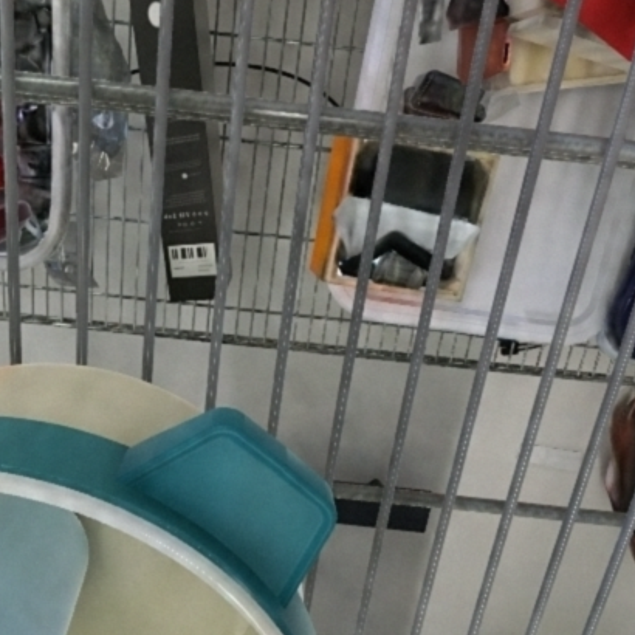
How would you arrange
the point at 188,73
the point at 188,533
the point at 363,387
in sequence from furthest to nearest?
the point at 363,387 → the point at 188,73 → the point at 188,533

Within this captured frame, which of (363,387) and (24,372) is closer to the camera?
(24,372)

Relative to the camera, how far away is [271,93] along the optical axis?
0.816m

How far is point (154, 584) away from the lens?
0.496 feet

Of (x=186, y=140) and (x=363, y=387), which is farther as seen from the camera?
(x=363, y=387)

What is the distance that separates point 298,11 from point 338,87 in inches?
4.42

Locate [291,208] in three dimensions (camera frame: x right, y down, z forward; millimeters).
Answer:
(-42, -164, 863)

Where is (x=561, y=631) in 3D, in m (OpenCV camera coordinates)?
(0.461, 0.603, 1.137)

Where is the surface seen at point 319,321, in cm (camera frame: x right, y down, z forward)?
(0.0, 0.7, 91.7)

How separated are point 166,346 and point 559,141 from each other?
808 mm

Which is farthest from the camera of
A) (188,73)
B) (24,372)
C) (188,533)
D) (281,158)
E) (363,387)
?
(363,387)

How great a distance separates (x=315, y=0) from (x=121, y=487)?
840 millimetres

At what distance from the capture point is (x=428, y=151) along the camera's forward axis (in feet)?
1.663

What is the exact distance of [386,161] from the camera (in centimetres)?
15.6

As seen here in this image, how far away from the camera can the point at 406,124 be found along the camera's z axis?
15.7 centimetres

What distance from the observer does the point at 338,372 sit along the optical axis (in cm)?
94.4

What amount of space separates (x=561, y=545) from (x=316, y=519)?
140 mm

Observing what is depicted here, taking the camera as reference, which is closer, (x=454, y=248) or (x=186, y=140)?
(x=454, y=248)

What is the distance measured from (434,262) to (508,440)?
920mm

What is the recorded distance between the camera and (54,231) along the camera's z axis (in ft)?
1.905

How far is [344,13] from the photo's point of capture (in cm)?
79.9

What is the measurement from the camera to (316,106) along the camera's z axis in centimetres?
15.0

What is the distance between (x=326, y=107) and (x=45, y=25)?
0.530 meters
